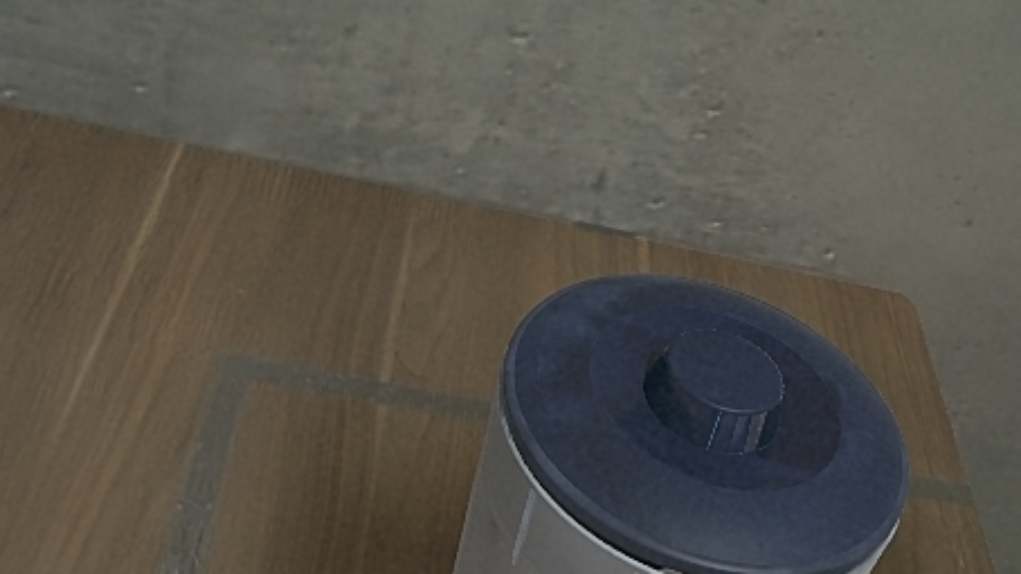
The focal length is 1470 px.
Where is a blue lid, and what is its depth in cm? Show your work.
Location: (797, 478)
Opposite edges: (512, 337), (892, 527)
Size in pixels = √((892 - 512)² + (527 - 337)²) = 425 px
True size ≈ 15.3 cm
Depth = focal length × true size / size in pixels = 1470 × 15.3 / 425 = 52.9 cm
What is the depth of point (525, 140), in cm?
105.4
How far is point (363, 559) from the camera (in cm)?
79.9
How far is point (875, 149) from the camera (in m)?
1.058
